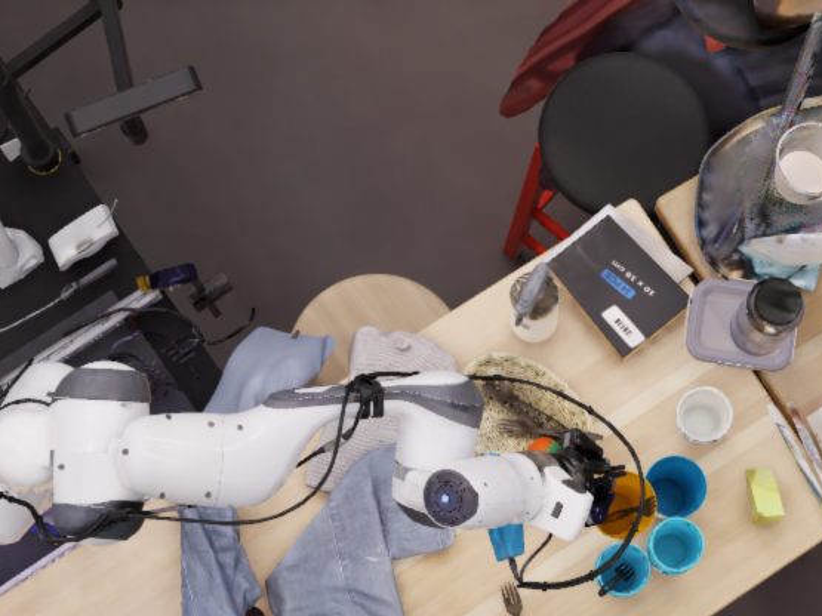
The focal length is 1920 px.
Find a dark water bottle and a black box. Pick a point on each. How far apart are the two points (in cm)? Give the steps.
Dark water bottle: at (754, 336), depth ≈ 272.5 cm
Black box: at (616, 267), depth ≈ 286.9 cm
Difference in the image plane ≈ 22.9 cm
Depth difference = 286.9 - 272.5 = 14.4 cm
Total distance = √(difference in the image plane² + depth difference²) = √(22.9² + 14.4²) = 27.1 cm
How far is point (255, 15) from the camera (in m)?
3.918
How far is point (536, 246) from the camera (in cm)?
372.9
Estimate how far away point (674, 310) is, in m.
2.867
